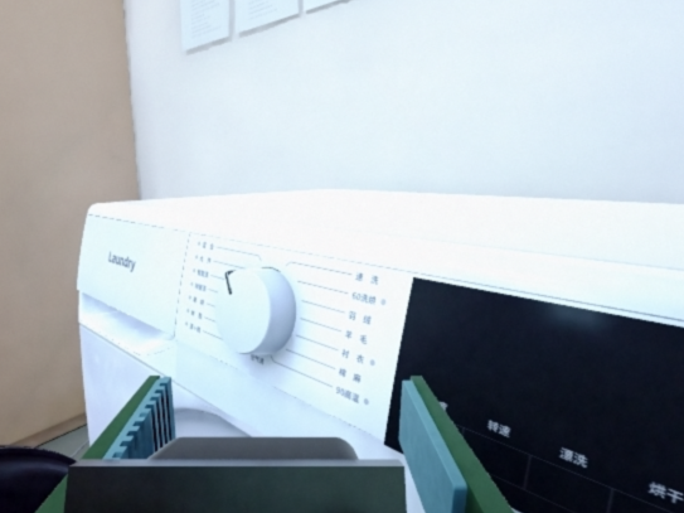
farther from lens, the spot at <622, 503> or the spot at <394, 344> = spot at <394, 344>
camera range to the spot at <503, 468> (millimetres) = 174
camera-to-spot at <588, 497> distance (millimetres) = 158
the spot at <454, 246> distance from the spot at <527, 390> (millimetres) = 75
the spot at <527, 390> depth value (millimetres) = 171
the spot at <454, 246> depth (millimetres) = 214
the spot at <107, 217> observed depth (millimetres) = 394
the spot at <588, 497> distance from the spot at <107, 217> (millimetres) = 428
